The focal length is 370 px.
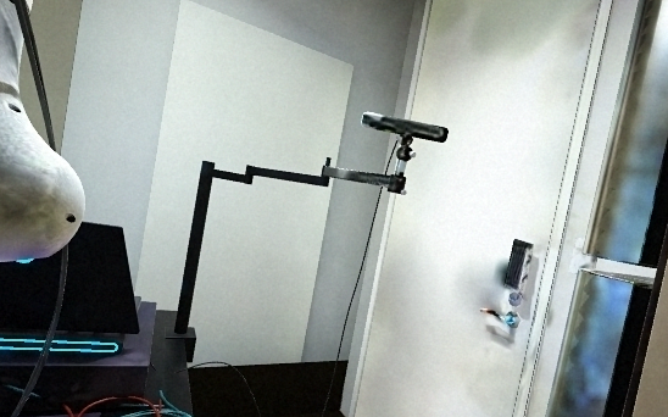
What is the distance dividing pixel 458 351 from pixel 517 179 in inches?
29.88

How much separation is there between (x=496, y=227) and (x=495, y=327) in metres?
0.40

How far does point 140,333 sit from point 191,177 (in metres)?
1.04

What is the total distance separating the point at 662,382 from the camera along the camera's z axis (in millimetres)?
285

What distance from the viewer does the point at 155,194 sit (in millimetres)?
1677

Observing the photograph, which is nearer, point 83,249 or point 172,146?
point 83,249

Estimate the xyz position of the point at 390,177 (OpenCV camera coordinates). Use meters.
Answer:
(0.111, -0.060, 0.732)

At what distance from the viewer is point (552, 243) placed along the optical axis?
51.20 inches

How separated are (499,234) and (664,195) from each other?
123.7 centimetres

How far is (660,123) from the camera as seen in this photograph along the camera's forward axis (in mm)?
339

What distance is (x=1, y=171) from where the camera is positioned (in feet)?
0.95

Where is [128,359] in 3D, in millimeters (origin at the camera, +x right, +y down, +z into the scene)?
(-398, 292, 702)

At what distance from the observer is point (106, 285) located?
0.70 metres

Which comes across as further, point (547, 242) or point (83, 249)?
point (547, 242)

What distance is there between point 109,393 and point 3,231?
0.53 metres

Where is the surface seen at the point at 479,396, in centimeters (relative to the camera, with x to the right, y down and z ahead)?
(58.0, 75.2, 145.6)

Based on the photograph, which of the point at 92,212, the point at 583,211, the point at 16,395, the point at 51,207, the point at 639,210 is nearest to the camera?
the point at 51,207

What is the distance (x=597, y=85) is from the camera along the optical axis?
1275 millimetres

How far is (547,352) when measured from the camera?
4.146 feet

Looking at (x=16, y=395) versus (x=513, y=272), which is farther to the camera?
(x=513, y=272)

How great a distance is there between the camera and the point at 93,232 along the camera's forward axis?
0.67 m

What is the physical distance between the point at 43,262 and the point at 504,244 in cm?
145.4

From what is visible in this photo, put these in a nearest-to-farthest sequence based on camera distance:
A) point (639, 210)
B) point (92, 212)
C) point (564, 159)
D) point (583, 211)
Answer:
point (639, 210)
point (583, 211)
point (564, 159)
point (92, 212)
